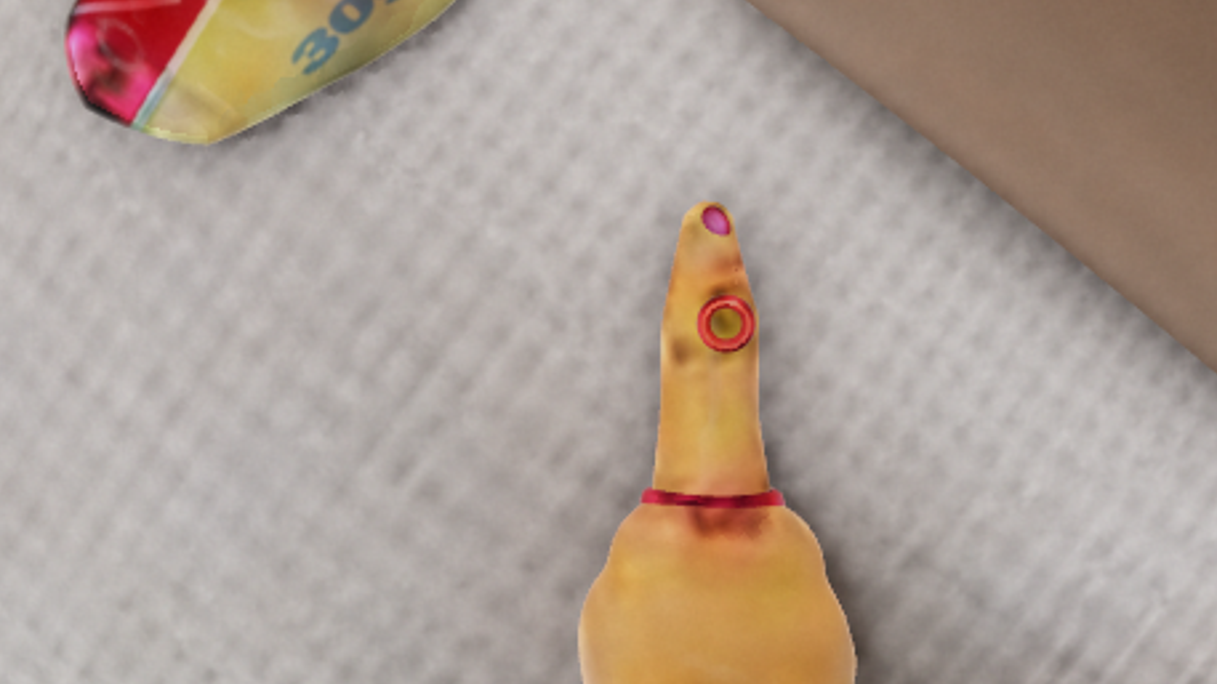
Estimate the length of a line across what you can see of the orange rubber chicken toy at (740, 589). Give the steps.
Real size: about 4.3 cm
Opposite edges: (583, 606), (828, 580)
Size in pixels = sqrt((828 - 583)^2 + (606 - 580)^2) = 246 px
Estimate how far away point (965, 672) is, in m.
0.212
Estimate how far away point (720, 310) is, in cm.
19.8
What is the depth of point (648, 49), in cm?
21.9
